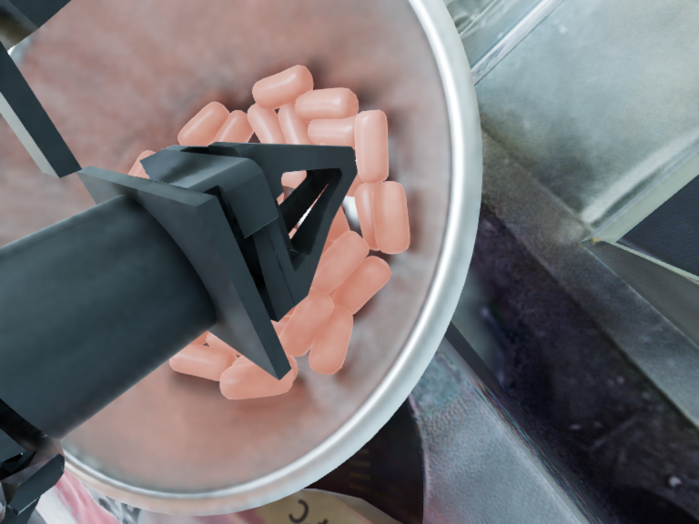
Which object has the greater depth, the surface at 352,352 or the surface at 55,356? The surface at 352,352
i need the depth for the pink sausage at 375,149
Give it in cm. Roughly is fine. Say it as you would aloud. Twenty centimetres
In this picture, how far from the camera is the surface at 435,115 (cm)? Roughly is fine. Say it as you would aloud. Fourteen centimetres
